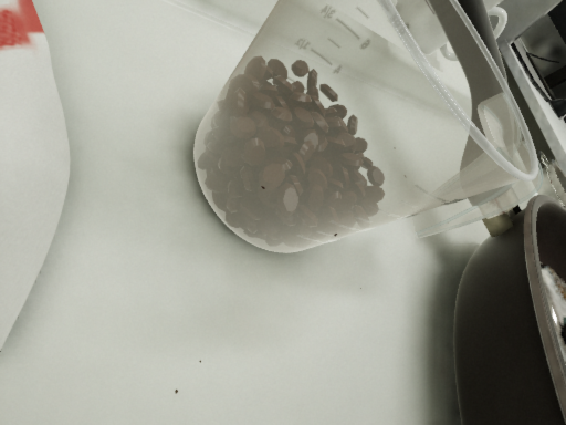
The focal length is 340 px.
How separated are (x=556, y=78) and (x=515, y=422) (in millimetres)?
1989

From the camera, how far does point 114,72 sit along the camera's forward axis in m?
0.119

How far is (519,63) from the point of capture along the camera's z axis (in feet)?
3.714

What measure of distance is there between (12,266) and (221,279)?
5.8 centimetres

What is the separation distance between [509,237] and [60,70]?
21.8 cm

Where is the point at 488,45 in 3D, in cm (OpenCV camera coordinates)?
(11.4, -9.2, 18.9)

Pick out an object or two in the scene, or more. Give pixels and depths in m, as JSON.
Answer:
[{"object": "clear cup", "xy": [352, 72], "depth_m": 0.066}]

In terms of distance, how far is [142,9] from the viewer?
139 millimetres

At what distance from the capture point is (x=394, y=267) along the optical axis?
0.185 metres

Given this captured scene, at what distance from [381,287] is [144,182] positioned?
0.401 feet

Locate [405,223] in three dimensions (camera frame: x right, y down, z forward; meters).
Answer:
(0.077, 0.007, 0.213)

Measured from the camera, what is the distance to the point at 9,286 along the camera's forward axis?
0.069 metres

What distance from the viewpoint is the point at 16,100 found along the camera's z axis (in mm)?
76

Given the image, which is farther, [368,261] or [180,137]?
[368,261]

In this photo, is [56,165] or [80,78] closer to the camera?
[56,165]

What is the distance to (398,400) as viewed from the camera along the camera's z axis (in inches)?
5.78

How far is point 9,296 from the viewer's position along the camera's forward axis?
69 millimetres

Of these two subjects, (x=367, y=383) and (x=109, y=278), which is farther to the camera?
(x=367, y=383)
